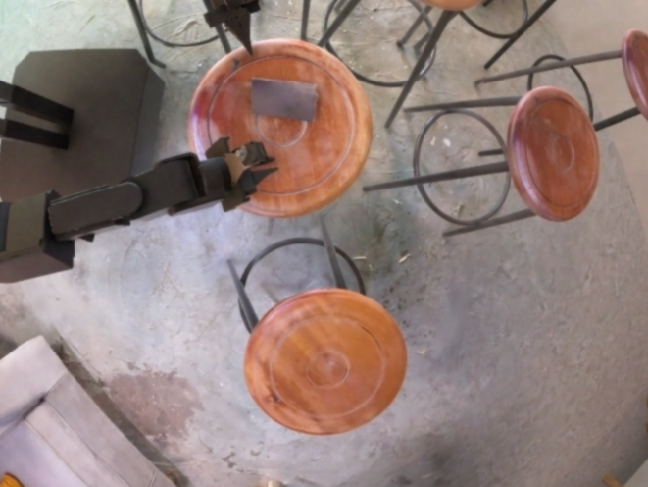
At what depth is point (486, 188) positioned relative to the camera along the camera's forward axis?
4.931 feet

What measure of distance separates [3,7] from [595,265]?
3466 millimetres

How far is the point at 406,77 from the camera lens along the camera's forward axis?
138.7 centimetres

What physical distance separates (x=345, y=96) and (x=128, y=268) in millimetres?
1151

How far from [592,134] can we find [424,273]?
36.46 inches

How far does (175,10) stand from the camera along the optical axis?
120.9 cm

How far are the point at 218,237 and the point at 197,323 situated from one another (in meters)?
0.368

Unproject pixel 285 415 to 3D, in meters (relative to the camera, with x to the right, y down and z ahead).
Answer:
(-0.071, 0.345, 0.673)

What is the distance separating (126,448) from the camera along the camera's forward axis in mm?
1248

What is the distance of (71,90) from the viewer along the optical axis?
3.191 feet

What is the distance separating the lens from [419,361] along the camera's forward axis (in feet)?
5.132

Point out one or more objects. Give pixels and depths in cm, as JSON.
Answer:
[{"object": "dark rectangular sheet", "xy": [285, 100], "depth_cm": 60.0}, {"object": "orange wooden stool", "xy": [352, 354], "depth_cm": 67.5}]

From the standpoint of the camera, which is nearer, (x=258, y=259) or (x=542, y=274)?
(x=258, y=259)

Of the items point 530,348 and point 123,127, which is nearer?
point 123,127

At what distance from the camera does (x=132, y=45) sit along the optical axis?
3.947 feet

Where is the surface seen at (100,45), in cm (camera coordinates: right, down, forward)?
(-93.9, -83.1, 117.7)

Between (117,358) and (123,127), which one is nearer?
(123,127)

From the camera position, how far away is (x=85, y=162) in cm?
101.9
